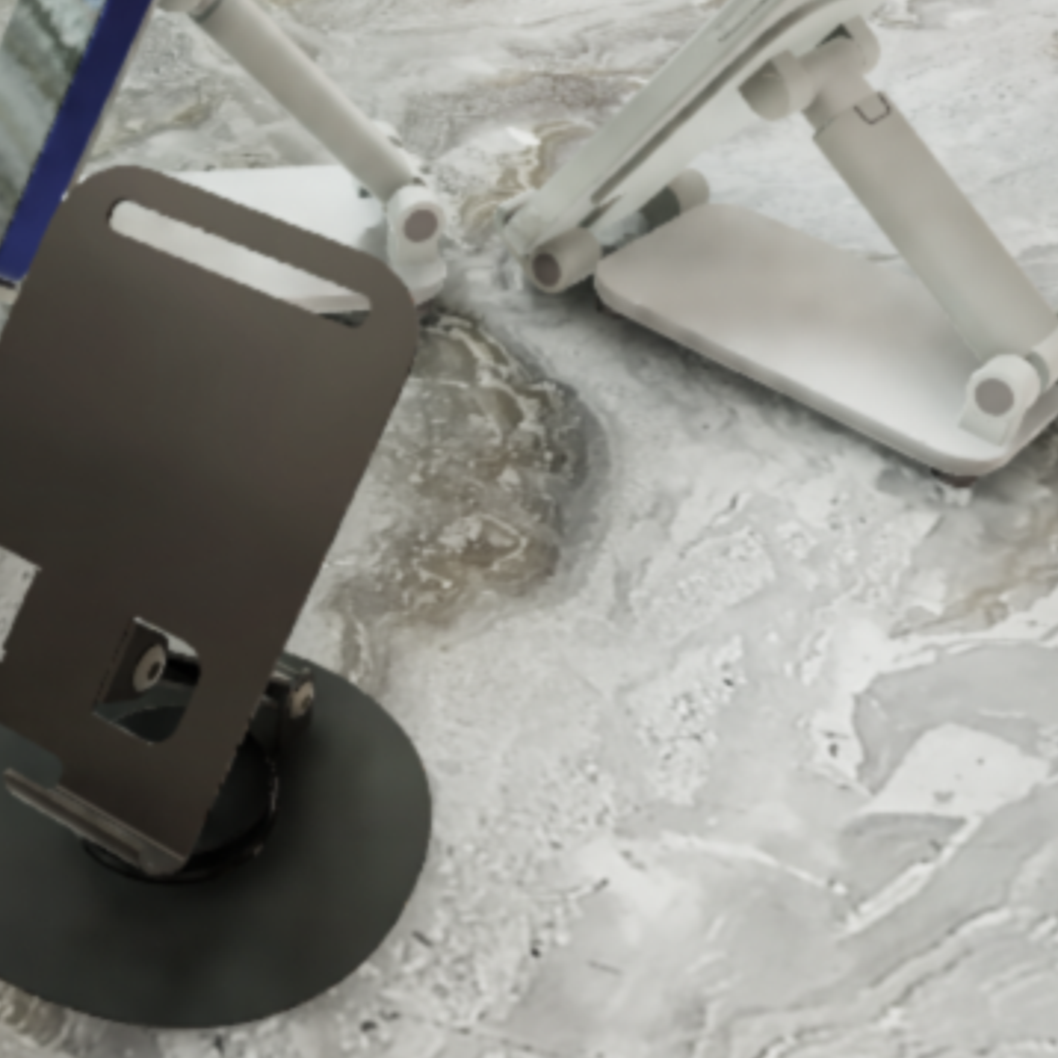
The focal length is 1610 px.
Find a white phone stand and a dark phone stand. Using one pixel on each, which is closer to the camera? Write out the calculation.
White phone stand: pixel (802, 326), depth ≈ 38.1 cm
Dark phone stand: pixel (42, 831), depth ≈ 26.1 cm
Comparison: 26.1 < 38.1
Closer to the camera: dark phone stand
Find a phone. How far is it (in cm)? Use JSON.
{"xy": [25, 122], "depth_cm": 34.8}
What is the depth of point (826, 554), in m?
0.332
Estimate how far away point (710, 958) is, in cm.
25.3
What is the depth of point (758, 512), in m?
0.341
